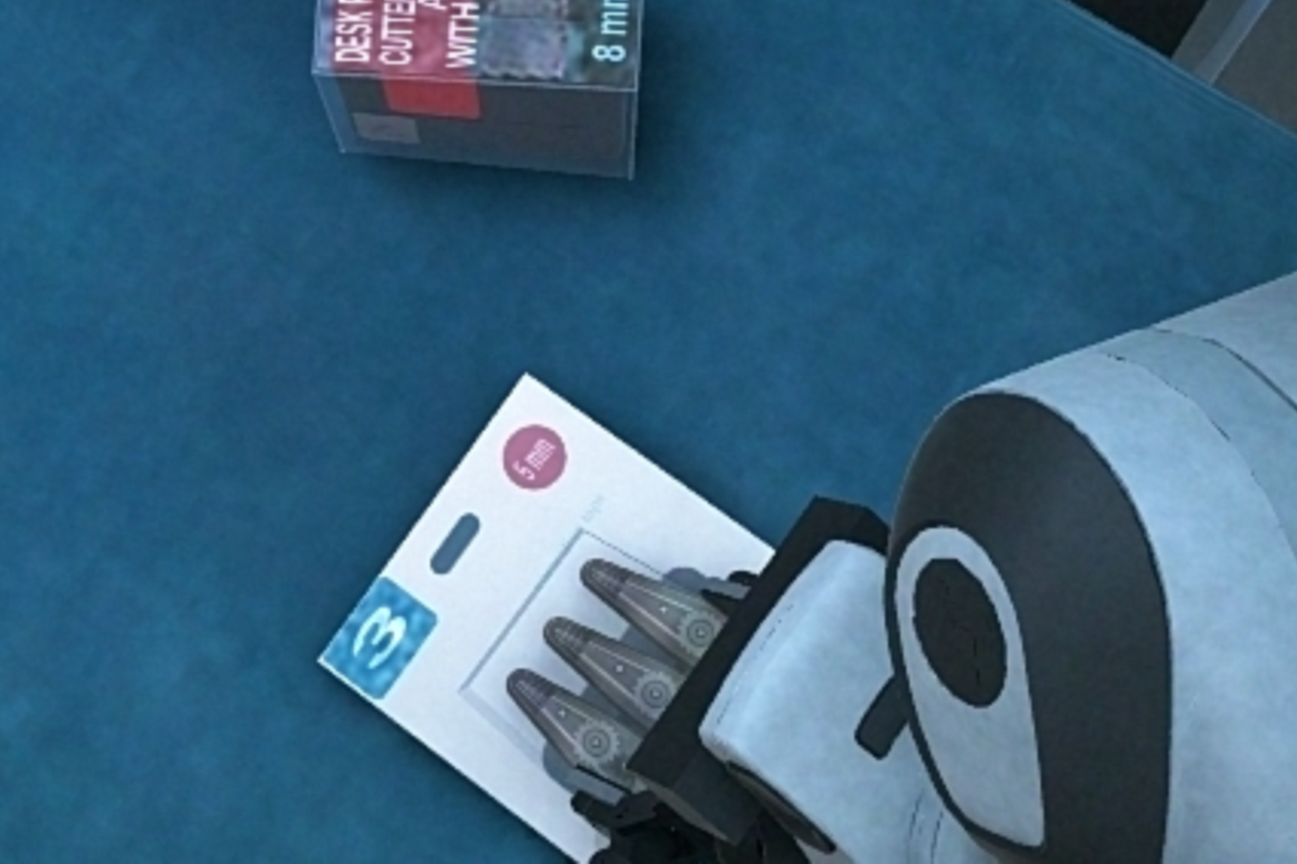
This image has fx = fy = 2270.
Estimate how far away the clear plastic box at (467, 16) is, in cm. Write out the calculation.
Actual size ≈ 11.3 cm
Edge pixels: (317, 8), (640, 27)
Size in pixels = √((640 - 317)² + (27 - 8)²) = 324 px
Depth = focal length × actual size / size in pixels = 2270 × 11.3 / 324 = 79.2 cm
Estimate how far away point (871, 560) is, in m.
0.567
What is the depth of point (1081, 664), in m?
0.457
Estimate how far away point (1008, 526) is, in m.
0.468
